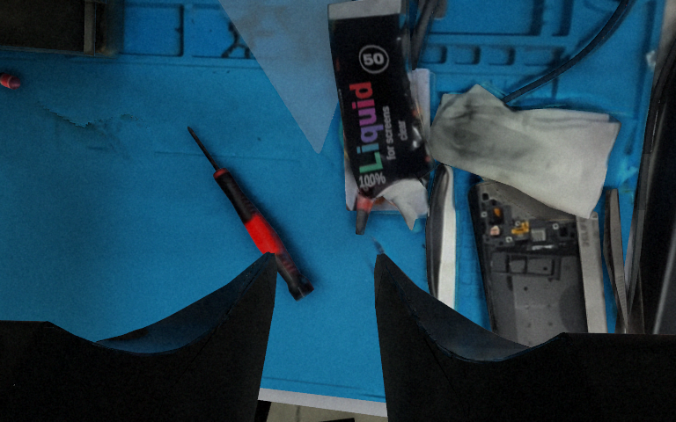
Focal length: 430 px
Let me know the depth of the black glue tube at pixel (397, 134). 26.5cm
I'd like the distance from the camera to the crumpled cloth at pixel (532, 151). 26.4cm
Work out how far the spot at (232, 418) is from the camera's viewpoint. 9.9cm
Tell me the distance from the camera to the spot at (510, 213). 27.3cm
